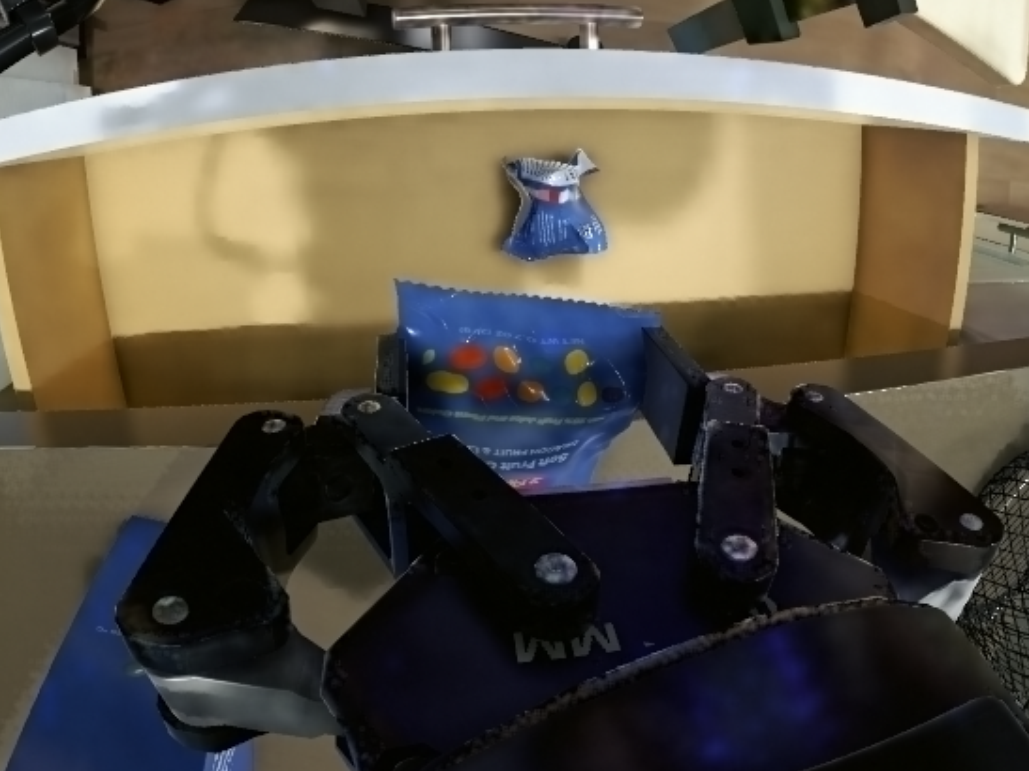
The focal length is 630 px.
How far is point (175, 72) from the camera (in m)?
1.005
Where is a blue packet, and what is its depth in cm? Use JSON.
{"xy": [542, 236], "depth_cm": 36.2}
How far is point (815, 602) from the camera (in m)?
0.069
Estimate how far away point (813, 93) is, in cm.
22.0
